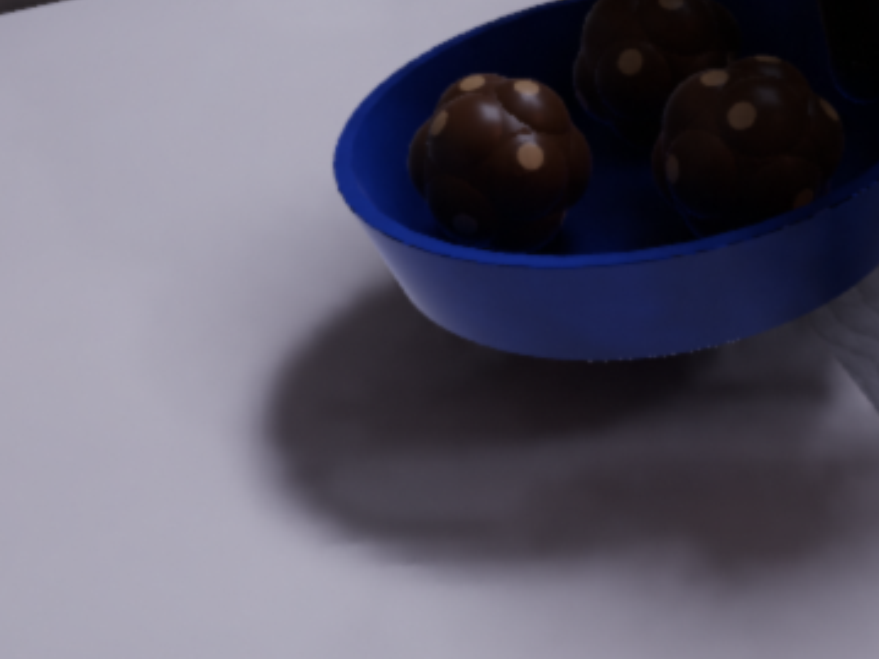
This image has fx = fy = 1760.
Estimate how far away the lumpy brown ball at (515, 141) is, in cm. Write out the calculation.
Real span ≈ 2.9 cm
Edge pixels: (449, 234), (552, 90)
Apparent span = sqrt((552 - 449)^2 + (234 - 90)^2) = 177 px
Depth = focal length * real span / apparent span = 1760 * 2.9 / 177 = 28.8 cm
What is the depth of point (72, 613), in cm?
28.7
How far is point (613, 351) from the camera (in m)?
0.28
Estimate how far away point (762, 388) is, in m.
0.31
